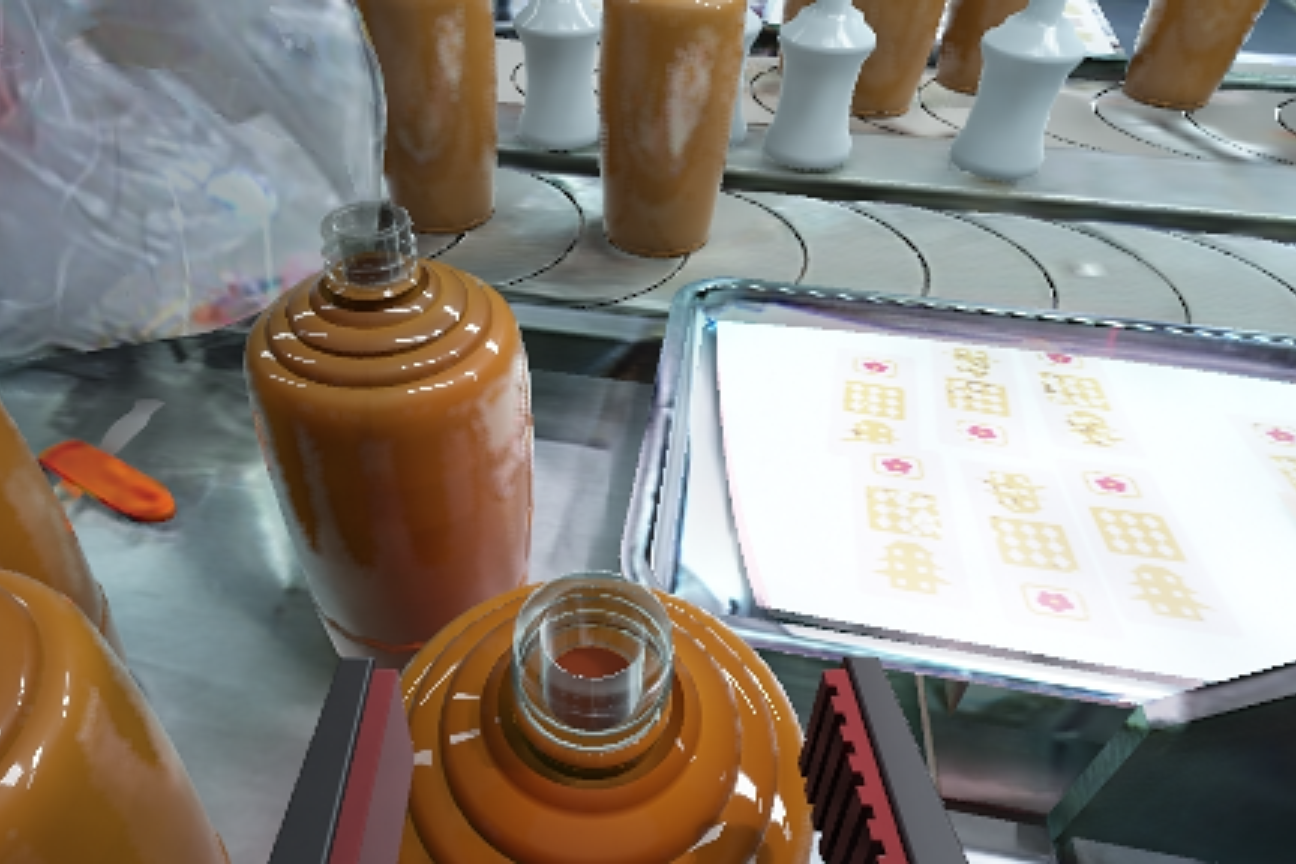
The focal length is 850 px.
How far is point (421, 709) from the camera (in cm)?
15.4
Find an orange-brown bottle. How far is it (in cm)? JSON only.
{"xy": [370, 523], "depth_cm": 25.2}
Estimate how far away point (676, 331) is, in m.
0.44
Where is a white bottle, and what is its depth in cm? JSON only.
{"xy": [1024, 97], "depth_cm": 61.2}
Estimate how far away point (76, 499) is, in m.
0.42
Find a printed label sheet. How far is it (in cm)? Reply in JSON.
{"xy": [889, 436], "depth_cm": 38.8}
